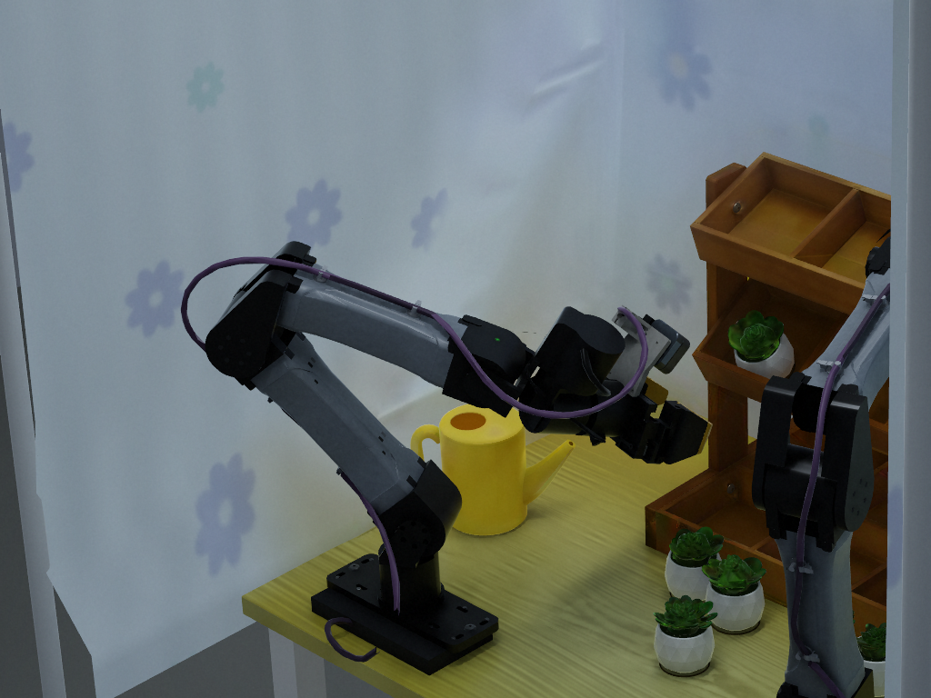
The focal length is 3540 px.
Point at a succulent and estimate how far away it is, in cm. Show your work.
Location: (761, 354)
Opposite edges: (735, 359), (787, 337)
Span in pixels = sqrt((787 - 735)^2 + (359 - 337)^2) = 56 px
Physical span ≈ 5.8 cm
Distance from the camera = focal length * physical span / span in pixels = 3540 * 5.8 / 56 = 366.6 cm
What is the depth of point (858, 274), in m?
3.601
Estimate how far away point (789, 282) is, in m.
3.602
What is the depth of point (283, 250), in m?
3.555
